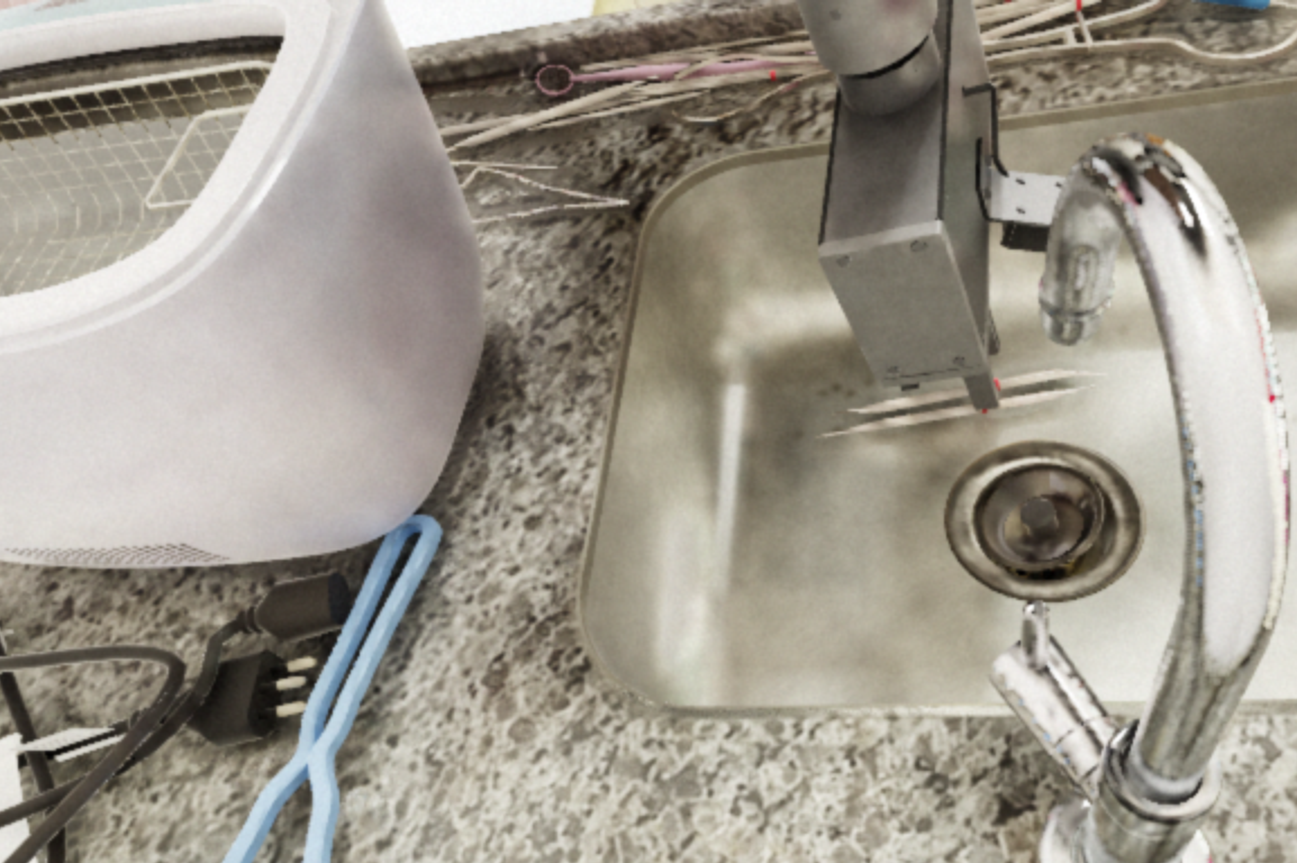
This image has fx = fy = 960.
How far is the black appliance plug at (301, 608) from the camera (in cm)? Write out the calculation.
Actual size ≈ 4.5 cm
Edges: (238, 624), (350, 596)
Size in the image = sqrt((350 - 238)^2 + (624 - 596)^2) = 115 px
Distance from the camera = focal length * actual size / size in the image = 960 * 4.5 / 115 = 37.6 cm
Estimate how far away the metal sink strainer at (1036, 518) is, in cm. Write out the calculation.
Actual size ≈ 6.3 cm
Edges: (978, 518), (1103, 518)
Size in the image = 1103 - 978 = 125 px
Distance from the camera = focal length * actual size / size in the image = 960 * 6.3 / 125 = 48.4 cm
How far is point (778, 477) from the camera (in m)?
0.53
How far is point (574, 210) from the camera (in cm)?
50.1
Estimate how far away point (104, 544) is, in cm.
37.6
